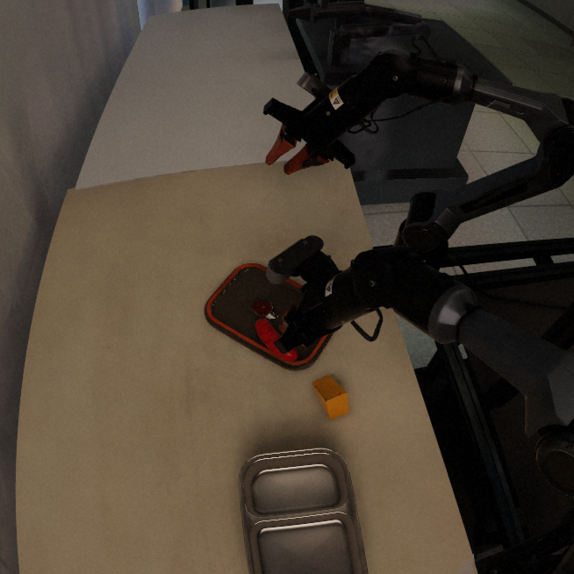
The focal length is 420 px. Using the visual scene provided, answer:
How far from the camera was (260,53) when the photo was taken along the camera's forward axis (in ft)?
4.530

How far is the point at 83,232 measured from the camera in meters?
0.866

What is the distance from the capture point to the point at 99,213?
89.8 centimetres

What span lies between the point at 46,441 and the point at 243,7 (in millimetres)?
2017

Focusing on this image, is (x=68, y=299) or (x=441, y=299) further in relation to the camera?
(x=68, y=299)

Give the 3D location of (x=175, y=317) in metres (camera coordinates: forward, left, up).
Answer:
(0.736, 0.203, -0.053)

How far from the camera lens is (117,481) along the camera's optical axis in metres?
0.564

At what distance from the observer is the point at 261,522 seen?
1.613ft

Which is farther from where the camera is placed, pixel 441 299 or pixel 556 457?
pixel 441 299

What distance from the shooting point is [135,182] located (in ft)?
3.138

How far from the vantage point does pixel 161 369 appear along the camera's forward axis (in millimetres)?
677

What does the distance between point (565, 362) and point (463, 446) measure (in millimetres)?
857

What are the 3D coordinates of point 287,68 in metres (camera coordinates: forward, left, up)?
(1.299, 0.018, 0.744)

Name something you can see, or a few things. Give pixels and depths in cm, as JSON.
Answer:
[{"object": "steel lunch box", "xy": [313, 521], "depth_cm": 52.4}]

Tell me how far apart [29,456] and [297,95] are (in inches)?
45.24

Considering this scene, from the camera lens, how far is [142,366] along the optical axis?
680mm

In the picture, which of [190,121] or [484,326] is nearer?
[484,326]

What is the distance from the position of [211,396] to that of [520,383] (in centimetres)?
49.0
